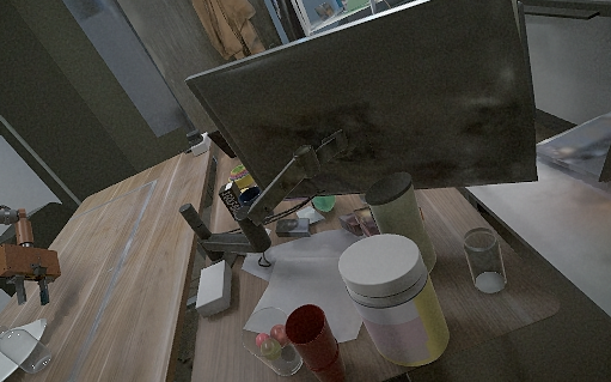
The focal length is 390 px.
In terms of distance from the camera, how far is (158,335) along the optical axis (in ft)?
2.867

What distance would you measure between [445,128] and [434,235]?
27.7 centimetres

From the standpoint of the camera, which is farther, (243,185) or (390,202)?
(243,185)

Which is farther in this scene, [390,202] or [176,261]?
[176,261]

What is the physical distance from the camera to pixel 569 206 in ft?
3.028

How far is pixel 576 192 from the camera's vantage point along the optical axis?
94.9 cm

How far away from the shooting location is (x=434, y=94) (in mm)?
635

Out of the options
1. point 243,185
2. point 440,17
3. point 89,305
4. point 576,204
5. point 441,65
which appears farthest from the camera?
point 243,185

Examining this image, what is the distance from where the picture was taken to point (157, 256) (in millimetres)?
1176

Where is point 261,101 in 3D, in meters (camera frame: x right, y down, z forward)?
(-0.088, -0.178, 0.773)

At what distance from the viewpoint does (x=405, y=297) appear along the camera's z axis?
1.789 ft

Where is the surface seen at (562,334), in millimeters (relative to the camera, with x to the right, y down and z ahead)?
(909, 508, 1374)

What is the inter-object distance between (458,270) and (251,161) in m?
0.522

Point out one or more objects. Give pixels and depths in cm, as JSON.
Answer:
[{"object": "canister", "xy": [367, 273], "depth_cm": 55.7}, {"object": "small clear jar", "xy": [488, 248], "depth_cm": 62.9}, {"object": "dark grey block", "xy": [305, 228], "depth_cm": 103.7}, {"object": "red cup", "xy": [304, 328], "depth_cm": 67.5}, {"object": "white small box", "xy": [207, 305], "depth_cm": 91.9}, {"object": "paper", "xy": [329, 246], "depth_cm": 96.5}]

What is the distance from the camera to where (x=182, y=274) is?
1.038 m

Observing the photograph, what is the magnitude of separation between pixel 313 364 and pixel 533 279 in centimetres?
40.3

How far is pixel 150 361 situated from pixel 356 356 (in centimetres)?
44.2

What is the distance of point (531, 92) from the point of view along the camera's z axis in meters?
1.497
